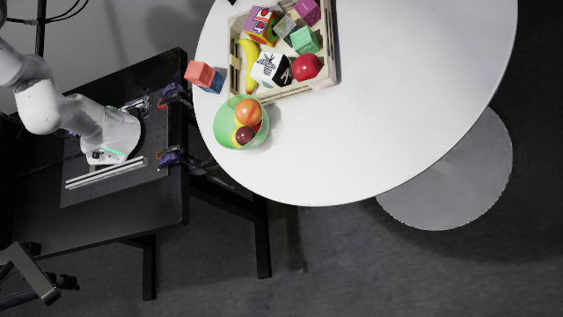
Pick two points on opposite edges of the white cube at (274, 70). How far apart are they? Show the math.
Real size ≈ 10.7 cm
Edge pixels: (256, 60), (292, 80)
Apparent size = √((292 − 256)² + (80 − 60)²) = 41 px
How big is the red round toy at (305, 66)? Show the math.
Real size ≈ 7.9 cm
Edge pixels: (292, 71), (321, 61)
Apparent size = √((321 − 292)² + (71 − 61)²) = 31 px
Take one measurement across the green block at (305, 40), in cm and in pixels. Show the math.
Real size ≈ 6.6 cm
Edge pixels: (293, 45), (316, 37)
Apparent size = √((316 − 293)² + (45 − 37)²) = 24 px
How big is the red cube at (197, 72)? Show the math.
Real size ≈ 7.6 cm
Edge pixels: (186, 68), (212, 78)
Apparent size = √((212 − 186)² + (78 − 68)²) = 28 px
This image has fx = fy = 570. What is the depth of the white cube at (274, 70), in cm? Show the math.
Depth = focal length × real size ÷ apparent size = 570 × 10.7 ÷ 41 = 148.8 cm
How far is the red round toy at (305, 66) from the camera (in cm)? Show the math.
Depth = focal length × real size ÷ apparent size = 570 × 7.9 ÷ 31 = 145.3 cm
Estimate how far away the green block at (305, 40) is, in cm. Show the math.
Depth = focal length × real size ÷ apparent size = 570 × 6.6 ÷ 24 = 156.8 cm
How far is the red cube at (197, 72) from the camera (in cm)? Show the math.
Depth = focal length × real size ÷ apparent size = 570 × 7.6 ÷ 28 = 154.7 cm
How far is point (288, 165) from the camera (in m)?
1.445
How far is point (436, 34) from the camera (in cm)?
135.2
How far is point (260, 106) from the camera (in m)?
1.440
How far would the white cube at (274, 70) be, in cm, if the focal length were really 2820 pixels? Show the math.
Depth = focal length × real size ÷ apparent size = 2820 × 10.7 ÷ 41 = 736.0 cm
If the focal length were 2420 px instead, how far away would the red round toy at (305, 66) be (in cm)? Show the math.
Depth = focal length × real size ÷ apparent size = 2420 × 7.9 ÷ 31 = 616.7 cm
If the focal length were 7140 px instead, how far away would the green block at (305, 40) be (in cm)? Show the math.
Depth = focal length × real size ÷ apparent size = 7140 × 6.6 ÷ 24 = 1963.5 cm
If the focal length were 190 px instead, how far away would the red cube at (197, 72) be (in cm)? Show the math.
Depth = focal length × real size ÷ apparent size = 190 × 7.6 ÷ 28 = 51.6 cm
